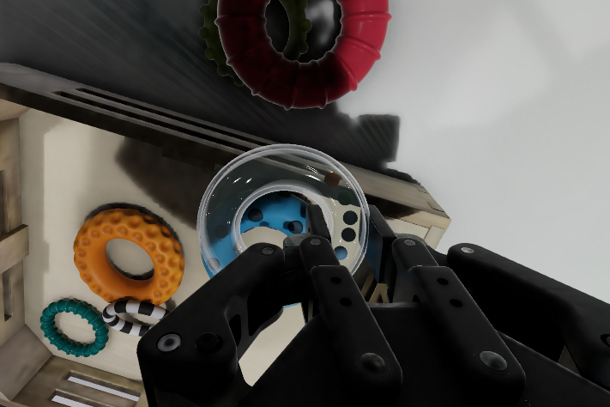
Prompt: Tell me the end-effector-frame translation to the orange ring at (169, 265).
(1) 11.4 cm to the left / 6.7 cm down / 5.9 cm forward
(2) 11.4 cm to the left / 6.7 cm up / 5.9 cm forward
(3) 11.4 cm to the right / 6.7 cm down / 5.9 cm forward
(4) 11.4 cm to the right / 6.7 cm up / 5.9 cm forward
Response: (1) 11.4 cm to the left / 6.7 cm down / 5.9 cm forward

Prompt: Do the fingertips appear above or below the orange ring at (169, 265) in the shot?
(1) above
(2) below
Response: (1) above

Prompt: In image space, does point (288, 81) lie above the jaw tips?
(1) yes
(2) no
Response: (1) yes

